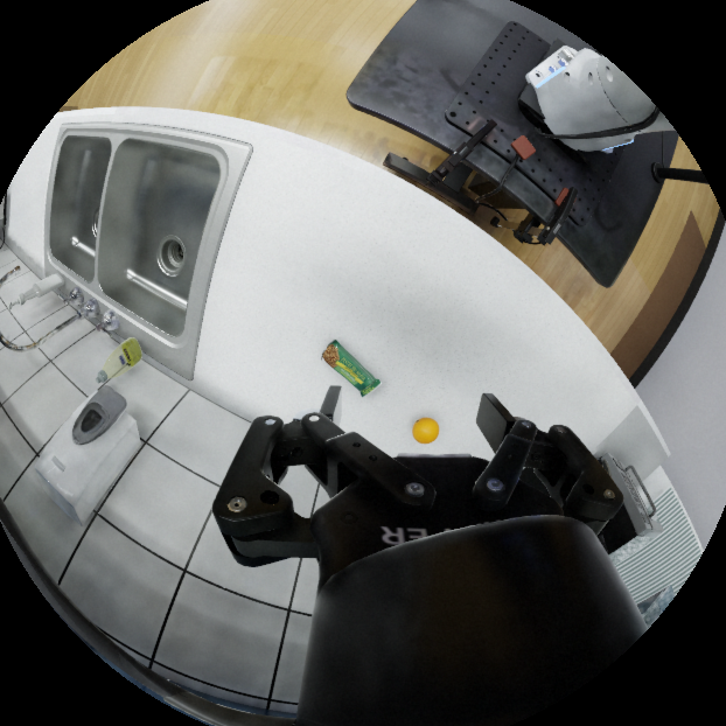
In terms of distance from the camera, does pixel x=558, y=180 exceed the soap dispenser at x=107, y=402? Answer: no
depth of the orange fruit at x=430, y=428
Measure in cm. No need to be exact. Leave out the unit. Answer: 54
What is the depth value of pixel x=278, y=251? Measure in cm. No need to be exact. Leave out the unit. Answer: 42
